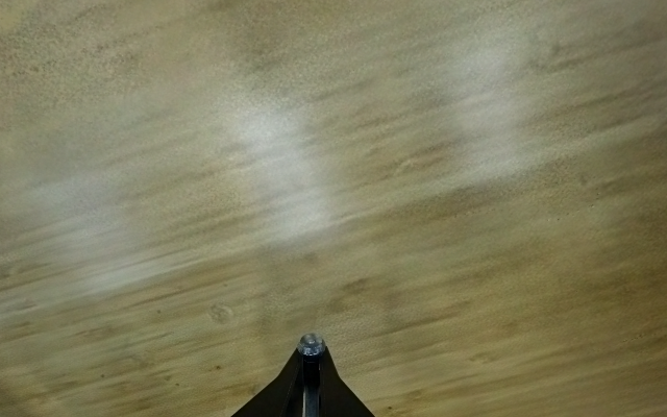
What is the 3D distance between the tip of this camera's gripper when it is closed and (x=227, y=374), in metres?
0.10

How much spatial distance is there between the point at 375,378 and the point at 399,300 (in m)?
0.06

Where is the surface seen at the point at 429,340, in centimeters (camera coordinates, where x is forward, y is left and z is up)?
(23.3, -5.6, -7.7)

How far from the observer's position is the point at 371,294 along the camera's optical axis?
0.22 meters

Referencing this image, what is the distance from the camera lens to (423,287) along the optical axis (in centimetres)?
22.0

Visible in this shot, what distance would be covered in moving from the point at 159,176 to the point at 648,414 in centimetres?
33.1

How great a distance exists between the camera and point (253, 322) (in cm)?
22.5

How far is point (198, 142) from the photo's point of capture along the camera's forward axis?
188 millimetres

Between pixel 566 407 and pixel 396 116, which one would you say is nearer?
pixel 396 116

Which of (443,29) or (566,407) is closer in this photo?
(443,29)

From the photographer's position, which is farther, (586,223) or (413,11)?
(586,223)

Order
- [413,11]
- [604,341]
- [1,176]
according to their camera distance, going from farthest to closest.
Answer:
1. [604,341]
2. [1,176]
3. [413,11]

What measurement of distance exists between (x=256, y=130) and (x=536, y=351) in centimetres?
20.5

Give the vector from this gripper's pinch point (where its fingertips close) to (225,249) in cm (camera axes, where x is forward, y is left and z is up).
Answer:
(4.3, 4.8, 4.1)

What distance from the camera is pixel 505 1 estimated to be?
17.0 centimetres

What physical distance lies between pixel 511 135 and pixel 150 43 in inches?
6.64

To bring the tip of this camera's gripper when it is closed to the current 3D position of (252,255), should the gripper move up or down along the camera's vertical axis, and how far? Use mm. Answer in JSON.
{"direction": "up", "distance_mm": 38}

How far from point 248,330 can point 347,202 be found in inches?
3.74

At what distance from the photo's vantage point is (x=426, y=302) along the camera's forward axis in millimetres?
223

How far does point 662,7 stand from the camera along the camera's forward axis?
0.565ft

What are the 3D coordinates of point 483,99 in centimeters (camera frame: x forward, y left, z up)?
(18.4, -6.9, 5.0)

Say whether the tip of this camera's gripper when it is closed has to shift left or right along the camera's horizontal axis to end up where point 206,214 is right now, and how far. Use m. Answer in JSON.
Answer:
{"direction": "left", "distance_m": 0.056}

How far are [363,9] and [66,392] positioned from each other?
0.27m

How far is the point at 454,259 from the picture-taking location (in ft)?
0.70

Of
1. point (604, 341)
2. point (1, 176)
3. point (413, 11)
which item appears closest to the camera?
point (413, 11)

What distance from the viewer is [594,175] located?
19.9 centimetres

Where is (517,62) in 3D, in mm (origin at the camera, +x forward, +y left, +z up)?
(179, -82, 66)
